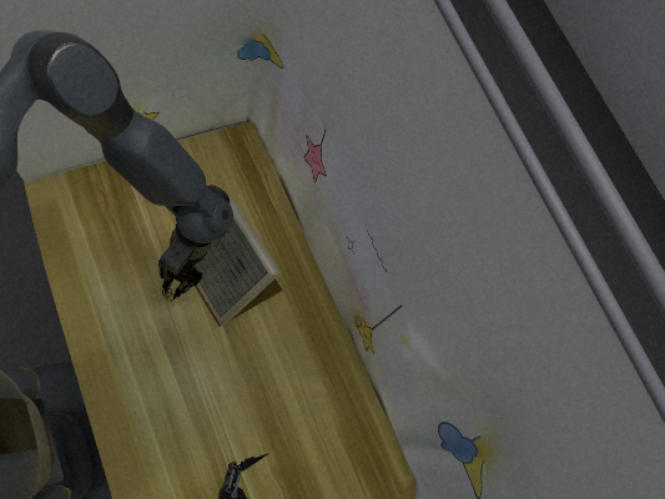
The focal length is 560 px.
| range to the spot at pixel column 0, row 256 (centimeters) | 192 |
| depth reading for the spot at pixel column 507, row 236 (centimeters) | 71 |
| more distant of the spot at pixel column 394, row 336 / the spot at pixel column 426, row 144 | spot at pixel column 394, row 336 |
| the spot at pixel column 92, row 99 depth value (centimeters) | 73 |
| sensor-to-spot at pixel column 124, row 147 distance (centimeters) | 82 |
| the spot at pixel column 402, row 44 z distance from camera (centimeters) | 78 |
